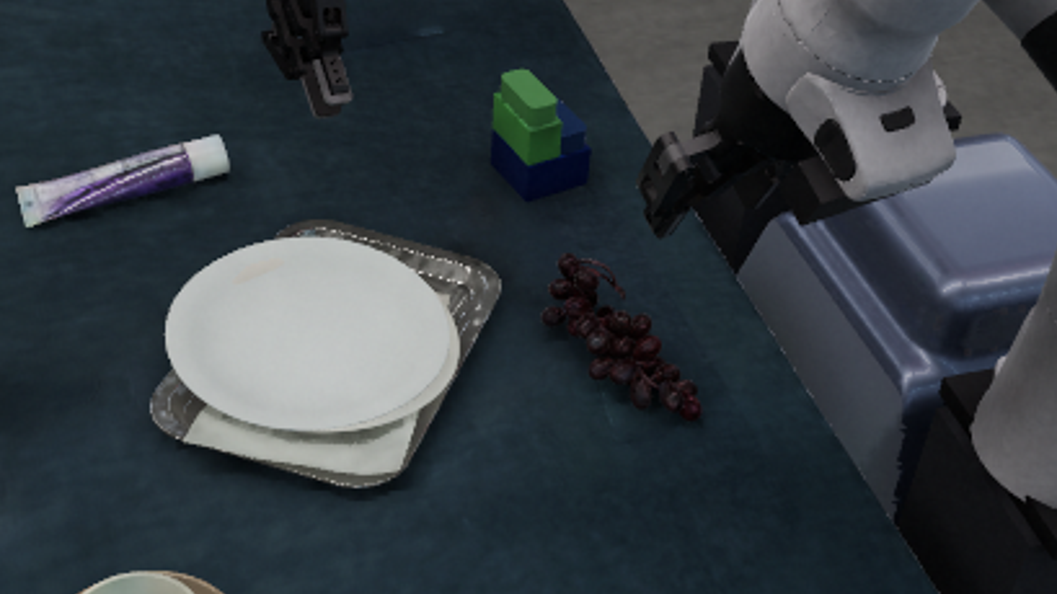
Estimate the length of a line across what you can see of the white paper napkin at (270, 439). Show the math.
True size ≈ 14.9 cm
Edges: (184, 439), (408, 441)
Apparent size = √((408 − 184)² + (441 − 439)²) = 224 px
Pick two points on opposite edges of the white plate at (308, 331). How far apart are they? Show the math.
True size ≈ 20.5 cm
Edges: (166, 334), (449, 334)
Apparent size = 449 − 166 = 283 px
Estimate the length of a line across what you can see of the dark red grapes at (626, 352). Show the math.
True size ≈ 15.1 cm
Edges: (560, 279), (687, 420)
Apparent size = √((687 − 560)² + (420 − 279)²) = 190 px
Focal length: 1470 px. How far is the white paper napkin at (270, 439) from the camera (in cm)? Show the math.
Distance from the camera = focal length × true size / apparent size = 1470 × 14.9 / 224 = 97.8 cm
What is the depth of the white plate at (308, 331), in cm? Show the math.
Distance from the camera = focal length × true size / apparent size = 1470 × 20.5 / 283 = 106.5 cm
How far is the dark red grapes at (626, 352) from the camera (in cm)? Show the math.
Distance from the camera = focal length × true size / apparent size = 1470 × 15.1 / 190 = 116.8 cm
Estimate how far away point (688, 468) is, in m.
1.057
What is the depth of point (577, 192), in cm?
130.3
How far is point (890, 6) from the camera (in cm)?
67.9
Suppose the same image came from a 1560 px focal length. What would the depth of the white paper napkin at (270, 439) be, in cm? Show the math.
Distance from the camera = focal length × true size / apparent size = 1560 × 14.9 / 224 = 103.8 cm
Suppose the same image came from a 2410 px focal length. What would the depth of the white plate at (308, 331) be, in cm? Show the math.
Distance from the camera = focal length × true size / apparent size = 2410 × 20.5 / 283 = 174.6 cm
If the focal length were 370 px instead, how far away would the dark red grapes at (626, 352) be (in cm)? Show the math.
Distance from the camera = focal length × true size / apparent size = 370 × 15.1 / 190 = 29.4 cm
